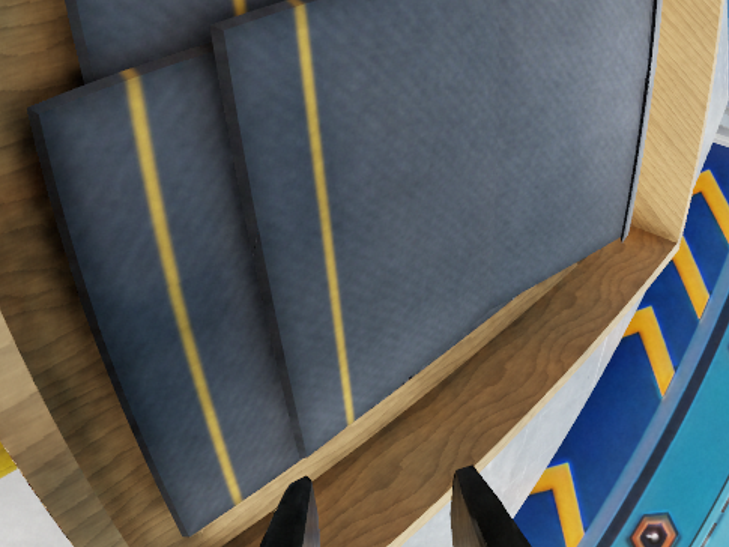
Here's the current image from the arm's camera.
> What is the separation between the fingertips and pixel (582, 75)?
134 millimetres
> What is the separation between the fingertips and pixel (146, 347)?
51 millimetres
> What is the separation between the fingertips and pixel (38, 27)?
98 millimetres
